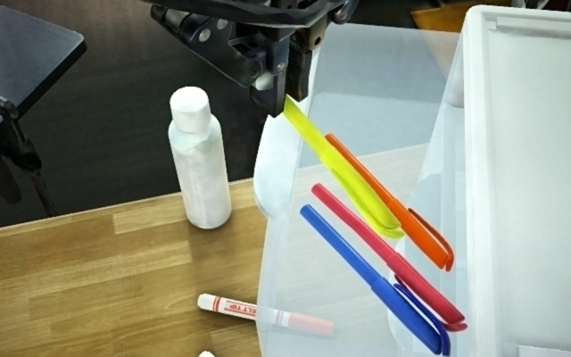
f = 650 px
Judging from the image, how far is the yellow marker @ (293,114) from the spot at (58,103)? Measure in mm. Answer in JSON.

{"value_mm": 1645}

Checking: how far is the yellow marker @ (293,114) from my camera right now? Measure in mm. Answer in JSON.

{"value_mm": 359}

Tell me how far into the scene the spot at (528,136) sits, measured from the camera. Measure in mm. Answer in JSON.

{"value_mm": 388}

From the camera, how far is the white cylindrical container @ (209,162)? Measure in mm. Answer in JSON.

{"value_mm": 615}

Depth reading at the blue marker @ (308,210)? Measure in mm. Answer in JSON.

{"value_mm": 441}

